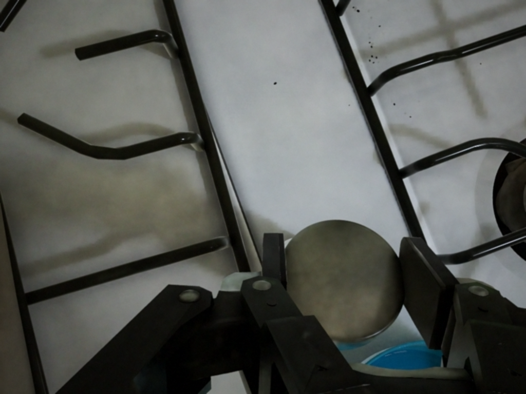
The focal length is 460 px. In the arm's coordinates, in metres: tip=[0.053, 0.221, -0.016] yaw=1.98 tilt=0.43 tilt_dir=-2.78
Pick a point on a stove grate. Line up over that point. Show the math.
Stove grate: pixel (172, 43)
Spot straight below the gripper: (325, 255)
Gap right in the image ≈ -0.078 m
Gap up in the image ≈ 0.114 m
Image right, in the arm's axes = (cos(yaw), sin(yaw)) = (cos(1.98), sin(1.98)) = (-0.398, 0.917)
Image up, in the arm's axes = (-sin(yaw), cos(yaw)) = (-0.917, -0.398)
Move = gap right × image right + gap up × image up = -0.078 × (-0.398, 0.917) + 0.114 × (-0.917, -0.398) = (-0.073, -0.117) m
Goal = tip + move = (0.053, 0.221) + (-0.073, -0.117) = (-0.020, 0.104) m
Distance to move = √((-0.073)² + (-0.117)²) = 0.138 m
Lined up before moving (within 0.02 m)? 0.138 ≥ 0.02, so no
